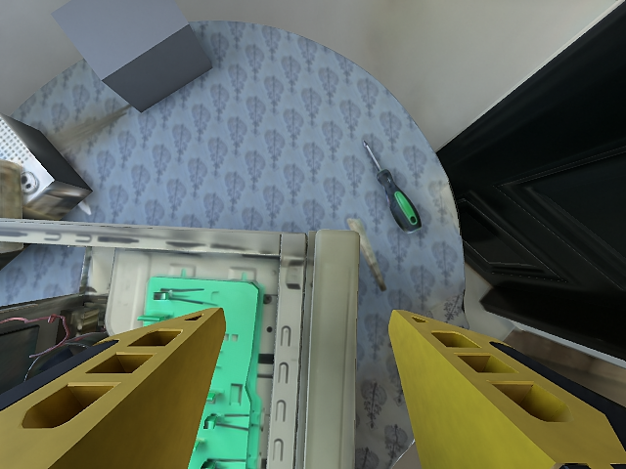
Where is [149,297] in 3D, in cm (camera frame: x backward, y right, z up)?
(-14.4, -12.1, -4.6)

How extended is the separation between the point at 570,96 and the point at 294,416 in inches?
21.17

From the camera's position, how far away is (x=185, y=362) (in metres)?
0.061

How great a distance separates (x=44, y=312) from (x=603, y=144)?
2.796ft

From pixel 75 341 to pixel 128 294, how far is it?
146mm

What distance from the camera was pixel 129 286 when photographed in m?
0.148

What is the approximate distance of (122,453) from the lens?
40mm

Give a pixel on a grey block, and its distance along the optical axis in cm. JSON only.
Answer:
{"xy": [148, 54], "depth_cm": 28.2}

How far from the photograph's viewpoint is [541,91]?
1.007 ft

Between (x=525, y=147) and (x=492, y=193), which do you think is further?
(x=492, y=193)

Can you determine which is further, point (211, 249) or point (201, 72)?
point (201, 72)

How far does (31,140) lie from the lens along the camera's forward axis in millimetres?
309

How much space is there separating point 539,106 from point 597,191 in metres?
0.213

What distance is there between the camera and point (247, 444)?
0.442 feet

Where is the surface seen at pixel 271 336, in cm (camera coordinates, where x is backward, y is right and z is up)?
(-14.2, -3.0, -7.4)

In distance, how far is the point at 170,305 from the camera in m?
0.143

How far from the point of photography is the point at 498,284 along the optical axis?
900 mm

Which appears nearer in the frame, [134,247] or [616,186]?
[134,247]
